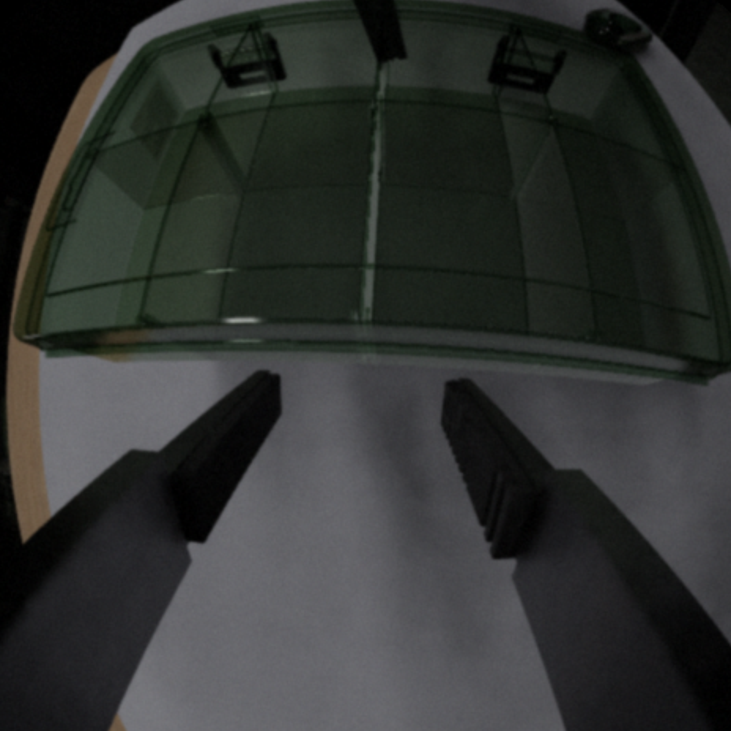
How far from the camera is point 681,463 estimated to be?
11.2 centimetres

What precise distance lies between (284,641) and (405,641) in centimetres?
5.4

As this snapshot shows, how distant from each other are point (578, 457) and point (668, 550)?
0.213 ft

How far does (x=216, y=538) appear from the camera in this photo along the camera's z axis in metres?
0.140

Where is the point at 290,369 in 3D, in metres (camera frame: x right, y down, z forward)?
(-0.030, 0.001, 0.147)

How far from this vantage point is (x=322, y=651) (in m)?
0.124

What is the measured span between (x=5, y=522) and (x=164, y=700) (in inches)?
67.63

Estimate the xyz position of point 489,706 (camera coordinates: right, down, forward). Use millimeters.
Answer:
(54, 146, 106)

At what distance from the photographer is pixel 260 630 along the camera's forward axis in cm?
12.9

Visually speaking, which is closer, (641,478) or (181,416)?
(641,478)

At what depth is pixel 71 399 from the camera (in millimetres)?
169

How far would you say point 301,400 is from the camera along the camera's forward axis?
0.144 meters

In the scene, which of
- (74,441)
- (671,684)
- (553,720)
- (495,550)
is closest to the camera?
(671,684)

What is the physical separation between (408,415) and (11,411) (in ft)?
1.055

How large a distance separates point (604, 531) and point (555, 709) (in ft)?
0.541

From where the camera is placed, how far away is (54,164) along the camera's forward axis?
0.860 feet

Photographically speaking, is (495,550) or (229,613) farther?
(229,613)

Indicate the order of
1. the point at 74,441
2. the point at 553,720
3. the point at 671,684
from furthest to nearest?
the point at 74,441, the point at 553,720, the point at 671,684

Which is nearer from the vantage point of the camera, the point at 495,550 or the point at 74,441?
the point at 495,550

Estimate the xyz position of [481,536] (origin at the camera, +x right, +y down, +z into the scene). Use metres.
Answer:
(0.043, 0.062, 0.123)

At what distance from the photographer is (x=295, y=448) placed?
14.1 cm

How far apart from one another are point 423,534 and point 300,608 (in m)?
0.062

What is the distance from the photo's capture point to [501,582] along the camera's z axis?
0.387 ft
